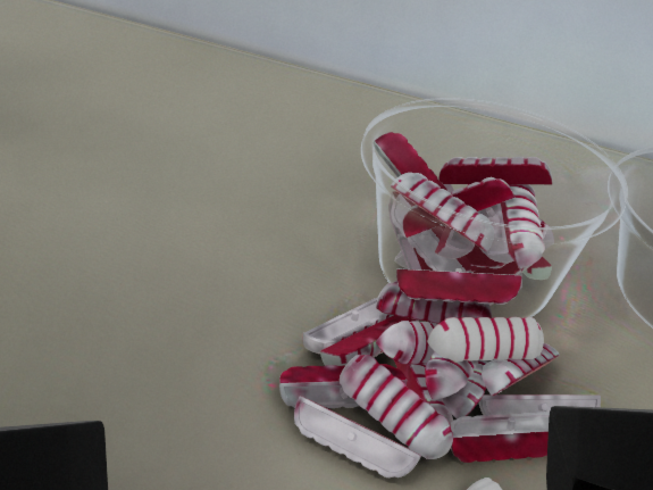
Which one is less deep in the scene, point (x=534, y=165) or point (x=647, y=467)?
=> point (x=647, y=467)
What's the distance between the red-white half-cylinders at pixel (x=475, y=430) and the white half shell at pixel (x=316, y=426)? (in m)
=> 0.063 metres
What is the distance between the camera and the white half shell at pixel (x=316, y=426)? (in m)
=> 0.307 metres
Compare point (x=304, y=381) with point (x=55, y=8): which one is closer to the camera?
=> point (x=304, y=381)
